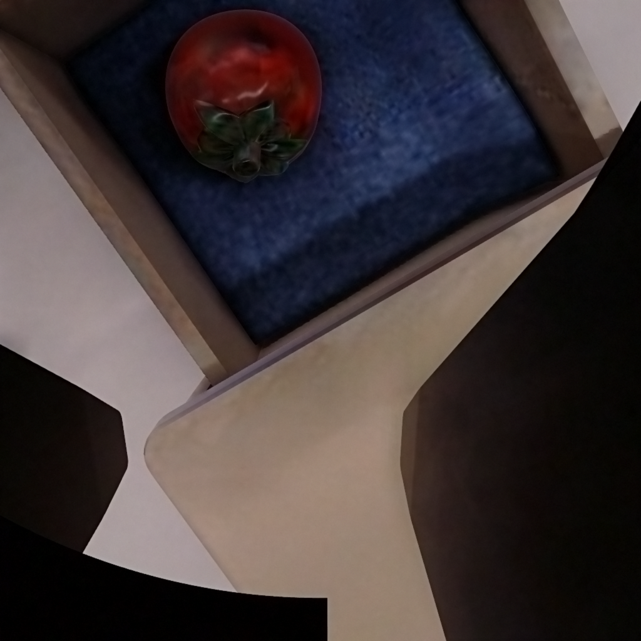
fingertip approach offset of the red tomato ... 5.7 cm
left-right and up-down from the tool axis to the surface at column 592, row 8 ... 10.6 cm to the right, 8.2 cm up
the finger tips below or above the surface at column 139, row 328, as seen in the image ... Below
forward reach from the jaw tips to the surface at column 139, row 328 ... 12.2 cm
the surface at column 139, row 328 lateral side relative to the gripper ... Left
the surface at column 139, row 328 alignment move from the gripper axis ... 6.0 cm to the left, 3.1 cm down
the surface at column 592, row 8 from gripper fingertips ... 19.8 cm
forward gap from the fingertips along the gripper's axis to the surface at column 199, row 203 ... 8.9 cm
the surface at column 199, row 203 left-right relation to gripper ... Left
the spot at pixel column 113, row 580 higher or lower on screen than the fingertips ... Lower
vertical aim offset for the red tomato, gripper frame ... 5.9 cm up
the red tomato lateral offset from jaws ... 0.8 cm to the left
